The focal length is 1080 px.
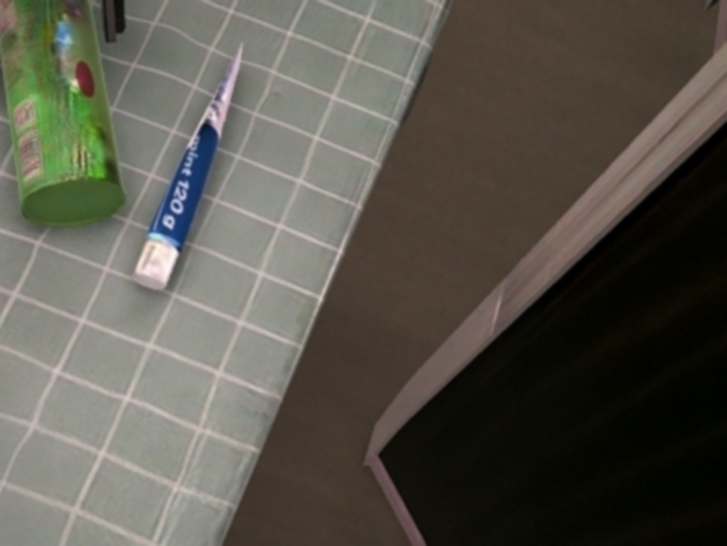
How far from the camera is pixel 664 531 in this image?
84.9cm

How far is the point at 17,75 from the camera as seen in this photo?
70.1 cm

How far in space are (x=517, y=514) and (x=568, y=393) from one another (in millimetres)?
231

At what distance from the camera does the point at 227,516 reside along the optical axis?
67.8 cm

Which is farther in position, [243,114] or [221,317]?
[243,114]

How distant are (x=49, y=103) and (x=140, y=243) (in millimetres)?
111

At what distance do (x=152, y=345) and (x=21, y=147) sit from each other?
15.2 cm

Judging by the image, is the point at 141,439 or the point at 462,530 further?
the point at 462,530

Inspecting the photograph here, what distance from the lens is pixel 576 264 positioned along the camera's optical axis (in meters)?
0.82

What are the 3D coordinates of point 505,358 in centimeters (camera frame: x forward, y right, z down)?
(98.5, 12.8, 7.8)

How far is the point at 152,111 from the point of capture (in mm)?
775

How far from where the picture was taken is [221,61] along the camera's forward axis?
2.635 feet

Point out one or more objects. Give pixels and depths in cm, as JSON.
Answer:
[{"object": "green chips can", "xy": [49, 160], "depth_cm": 67.3}]

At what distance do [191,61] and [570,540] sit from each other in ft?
1.81

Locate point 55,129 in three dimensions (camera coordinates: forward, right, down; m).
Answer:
(0.680, -0.196, -0.091)

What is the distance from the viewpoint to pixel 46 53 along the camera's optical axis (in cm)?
70.0

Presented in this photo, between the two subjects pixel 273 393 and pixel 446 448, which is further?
pixel 446 448

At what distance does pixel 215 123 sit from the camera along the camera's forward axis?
0.74 meters
